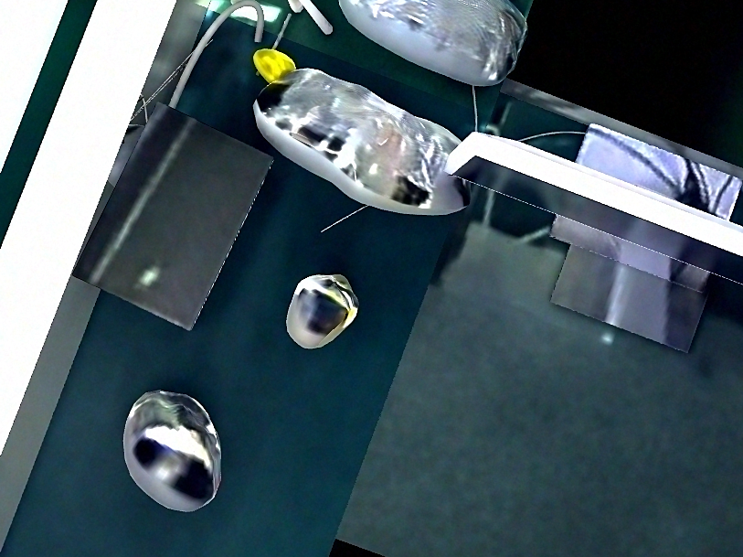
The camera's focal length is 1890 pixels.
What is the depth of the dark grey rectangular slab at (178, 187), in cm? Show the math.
Actual size ≈ 23.8 cm
Endpoints: (124, 300), (209, 126)
Size in the image = √((209 - 124)² + (300 - 126)²) = 194 px
Distance = focal length · actual size / size in the image = 1890 · 23.8 / 194 = 231.9 cm
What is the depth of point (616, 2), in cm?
333.6
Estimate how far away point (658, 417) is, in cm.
254.6
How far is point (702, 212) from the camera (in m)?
2.177
